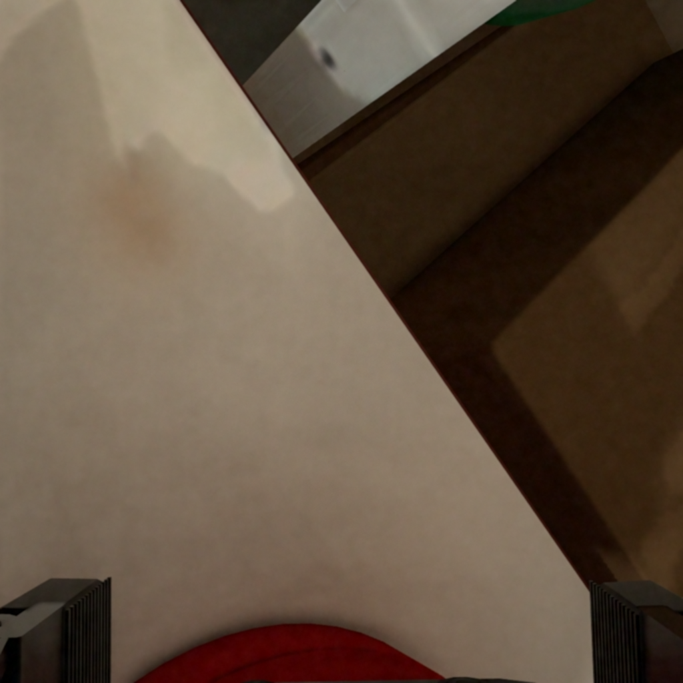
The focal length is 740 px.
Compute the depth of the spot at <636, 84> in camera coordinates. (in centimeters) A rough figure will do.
52

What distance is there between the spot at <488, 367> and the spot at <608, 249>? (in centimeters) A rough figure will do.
8

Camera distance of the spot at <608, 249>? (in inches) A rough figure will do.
12

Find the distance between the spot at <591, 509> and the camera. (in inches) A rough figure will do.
12

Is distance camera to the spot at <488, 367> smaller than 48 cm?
Yes

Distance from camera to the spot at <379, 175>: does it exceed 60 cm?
No

